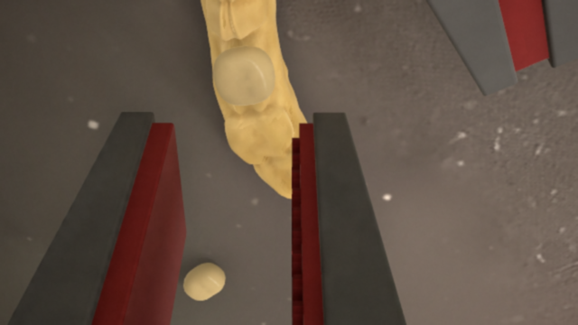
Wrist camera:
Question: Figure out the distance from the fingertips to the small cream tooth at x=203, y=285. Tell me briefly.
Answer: The small cream tooth at x=203, y=285 sits 56 mm from the gripper's fingertips.

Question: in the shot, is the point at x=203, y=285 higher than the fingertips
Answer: No.

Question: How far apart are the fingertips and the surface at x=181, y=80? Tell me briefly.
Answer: Right now, the surface at x=181, y=80 is 35 mm from the gripper tips.

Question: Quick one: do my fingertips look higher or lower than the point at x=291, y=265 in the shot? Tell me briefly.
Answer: The fingertips are higher in the shot.

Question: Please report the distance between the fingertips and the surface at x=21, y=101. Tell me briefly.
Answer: The distance from the fingertips to the surface at x=21, y=101 is 54 mm.

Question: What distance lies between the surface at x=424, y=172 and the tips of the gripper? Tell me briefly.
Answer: Measured from the fingertips, the surface at x=424, y=172 is 53 mm away.

